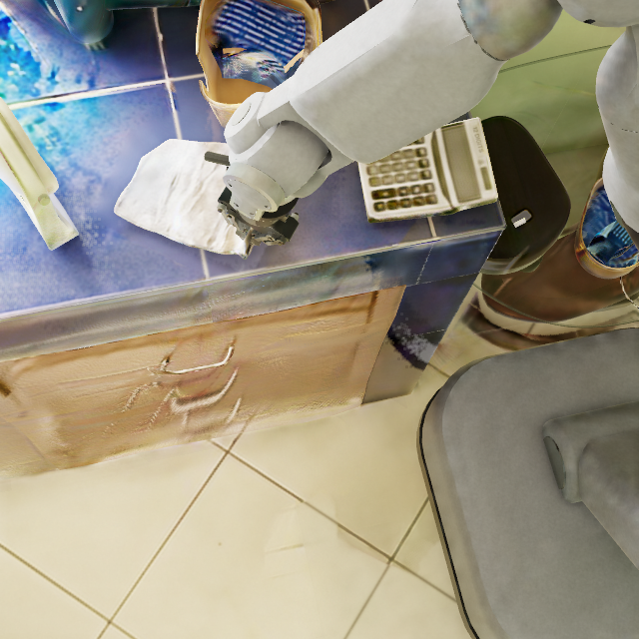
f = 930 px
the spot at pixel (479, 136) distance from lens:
4.0 ft
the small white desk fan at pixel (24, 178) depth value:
3.3 ft
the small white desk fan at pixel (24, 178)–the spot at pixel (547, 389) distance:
3.6 ft
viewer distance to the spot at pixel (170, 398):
5.3 ft
